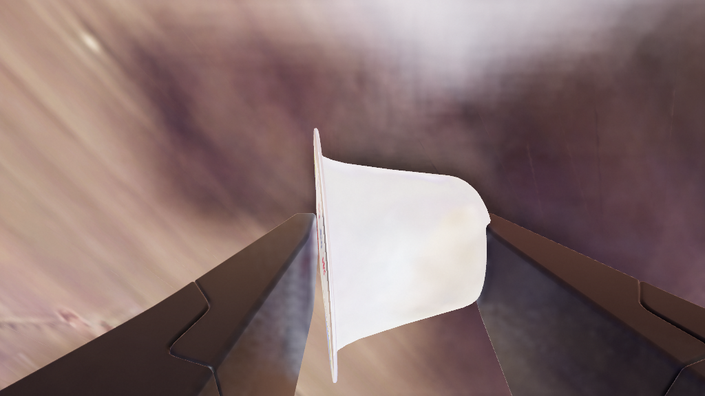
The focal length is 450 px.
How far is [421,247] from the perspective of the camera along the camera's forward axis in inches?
3.02

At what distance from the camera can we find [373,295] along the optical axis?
0.247 feet

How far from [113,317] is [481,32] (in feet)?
0.559

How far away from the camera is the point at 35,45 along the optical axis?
114 millimetres

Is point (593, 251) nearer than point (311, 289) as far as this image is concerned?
No

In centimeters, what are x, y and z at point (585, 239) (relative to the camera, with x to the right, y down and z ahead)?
(5.3, 0.9, 10.2)

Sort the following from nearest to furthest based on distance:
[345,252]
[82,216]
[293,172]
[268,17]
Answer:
[345,252] → [268,17] → [293,172] → [82,216]

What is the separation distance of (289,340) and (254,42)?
6.4 cm

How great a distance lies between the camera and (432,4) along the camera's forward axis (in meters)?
0.084

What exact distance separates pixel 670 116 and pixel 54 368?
0.331 feet

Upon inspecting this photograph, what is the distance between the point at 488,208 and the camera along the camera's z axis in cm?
10.4

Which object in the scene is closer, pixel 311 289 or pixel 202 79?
pixel 311 289

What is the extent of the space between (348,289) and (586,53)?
0.061m

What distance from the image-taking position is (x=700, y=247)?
95mm

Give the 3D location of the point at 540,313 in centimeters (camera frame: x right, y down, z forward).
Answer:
(2.7, 1.6, 6.3)

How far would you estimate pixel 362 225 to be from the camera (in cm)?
7.5

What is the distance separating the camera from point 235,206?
0.414ft
